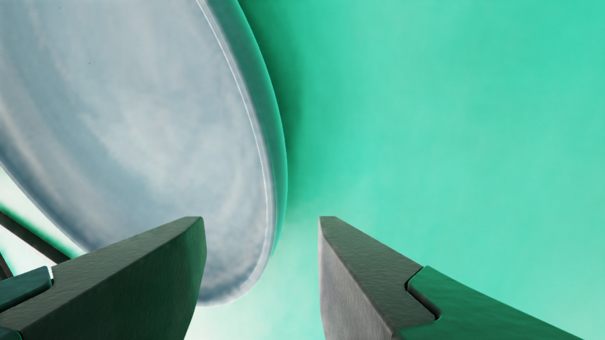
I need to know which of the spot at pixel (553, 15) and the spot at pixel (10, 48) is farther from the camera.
The spot at pixel (10, 48)
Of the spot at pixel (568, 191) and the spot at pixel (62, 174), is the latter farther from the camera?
Yes
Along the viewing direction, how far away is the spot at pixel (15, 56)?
221mm
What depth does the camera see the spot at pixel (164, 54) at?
163mm
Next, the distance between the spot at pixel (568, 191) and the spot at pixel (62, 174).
237mm
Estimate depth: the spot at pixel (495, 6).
102mm
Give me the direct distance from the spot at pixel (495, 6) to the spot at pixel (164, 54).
111mm
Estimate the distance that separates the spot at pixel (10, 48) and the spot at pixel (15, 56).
4mm
